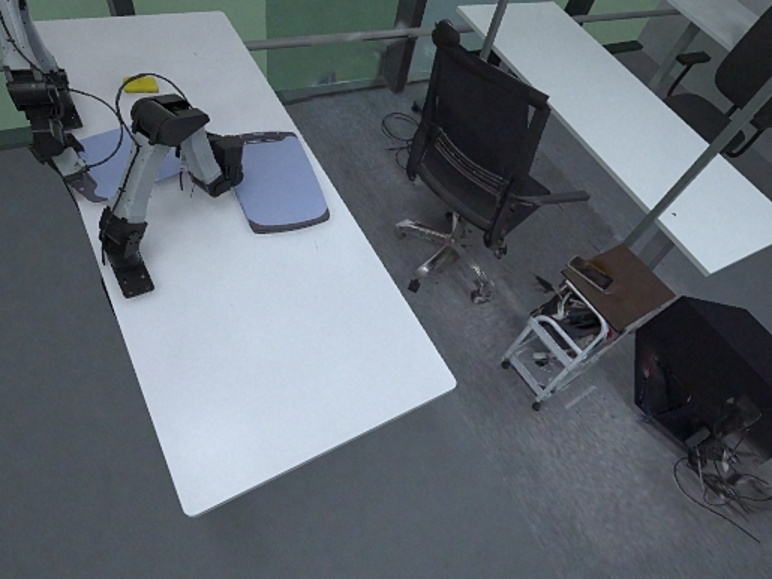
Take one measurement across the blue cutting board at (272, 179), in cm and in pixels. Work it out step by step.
Physical span ~ 24.3 cm
Edge pixels: (237, 191), (311, 167)
Apparent span = sqrt((311 - 237)**2 + (191 - 167)**2) = 78 px
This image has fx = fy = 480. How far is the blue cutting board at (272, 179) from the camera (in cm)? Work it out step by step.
Depth = focal length * physical span / apparent span = 480 * 24.3 / 78 = 149.5 cm
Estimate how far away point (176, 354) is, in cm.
111.1
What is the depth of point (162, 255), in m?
1.238
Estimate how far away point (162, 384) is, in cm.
106.9
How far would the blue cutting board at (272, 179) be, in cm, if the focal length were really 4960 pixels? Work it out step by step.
Depth = focal length * physical span / apparent span = 4960 * 24.3 / 78 = 1545.2 cm
